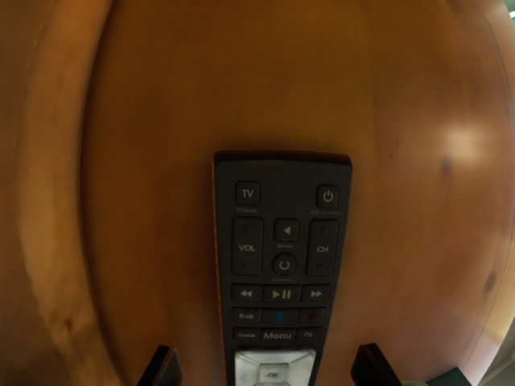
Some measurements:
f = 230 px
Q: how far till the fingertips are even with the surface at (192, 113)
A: ~2.3 centimetres
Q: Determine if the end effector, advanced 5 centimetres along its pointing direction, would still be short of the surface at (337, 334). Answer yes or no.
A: no
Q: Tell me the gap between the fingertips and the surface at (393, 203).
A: ~9.4 centimetres
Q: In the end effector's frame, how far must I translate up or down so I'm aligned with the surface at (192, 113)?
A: 10.7 centimetres up
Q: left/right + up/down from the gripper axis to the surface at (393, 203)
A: 6.5 centimetres right, 6.5 centimetres up
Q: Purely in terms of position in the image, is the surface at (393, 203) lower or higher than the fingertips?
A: higher
